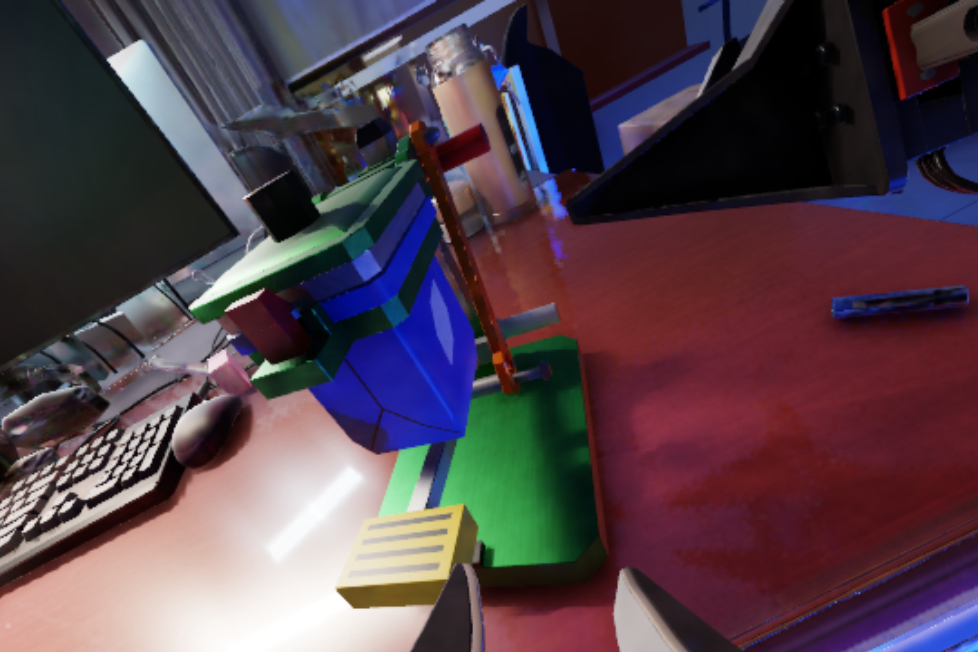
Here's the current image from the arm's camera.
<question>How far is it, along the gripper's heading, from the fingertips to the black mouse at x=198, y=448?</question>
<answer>10.9in</answer>
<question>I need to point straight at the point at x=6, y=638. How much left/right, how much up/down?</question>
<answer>13.5in left, 8.9in down</answer>
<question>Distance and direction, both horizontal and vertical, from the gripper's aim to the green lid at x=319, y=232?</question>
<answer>2.0in left, 2.5in up</answer>
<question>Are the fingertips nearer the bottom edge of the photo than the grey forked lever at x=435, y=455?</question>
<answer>yes</answer>
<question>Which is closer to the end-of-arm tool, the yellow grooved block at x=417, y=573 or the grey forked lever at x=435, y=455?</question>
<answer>the yellow grooved block</answer>
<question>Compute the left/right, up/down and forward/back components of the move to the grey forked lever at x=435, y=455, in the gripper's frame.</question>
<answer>0.9in left, 1.0in down, 3.6in forward</answer>
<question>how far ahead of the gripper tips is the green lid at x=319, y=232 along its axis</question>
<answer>2.2in</answer>
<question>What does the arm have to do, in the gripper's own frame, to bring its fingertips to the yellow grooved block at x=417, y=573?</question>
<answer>1.1in left, 1.3in down, 1.5in forward</answer>
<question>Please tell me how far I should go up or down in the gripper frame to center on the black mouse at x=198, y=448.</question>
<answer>4.8in down</answer>
